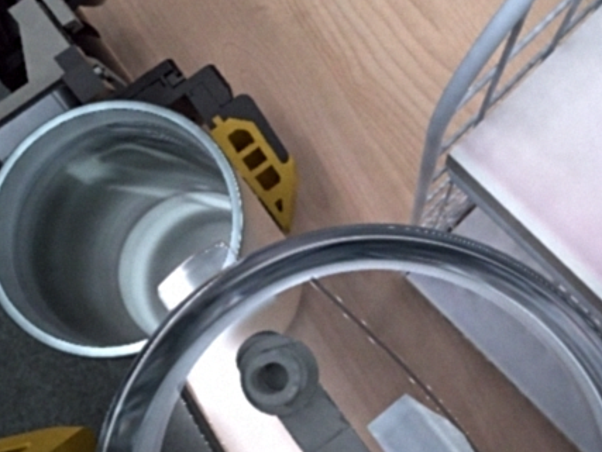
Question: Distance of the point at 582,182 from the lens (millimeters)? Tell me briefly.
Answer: In camera coordinates, the point at 582,182 has a depth of 141 mm.

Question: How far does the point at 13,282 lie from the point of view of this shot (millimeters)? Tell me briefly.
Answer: Measured from the camera, the point at 13,282 is 209 mm away.

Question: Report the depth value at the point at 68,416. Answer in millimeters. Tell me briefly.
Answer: Along the camera's viewing axis, the point at 68,416 is 1023 mm out.

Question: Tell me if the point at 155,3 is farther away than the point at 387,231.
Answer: Yes.

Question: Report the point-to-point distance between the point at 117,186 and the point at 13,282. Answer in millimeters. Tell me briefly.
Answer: The point at 117,186 and the point at 13,282 sit about 71 mm from each other.

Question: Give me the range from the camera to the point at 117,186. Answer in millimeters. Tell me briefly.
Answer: Measured from the camera, the point at 117,186 is 268 mm away.

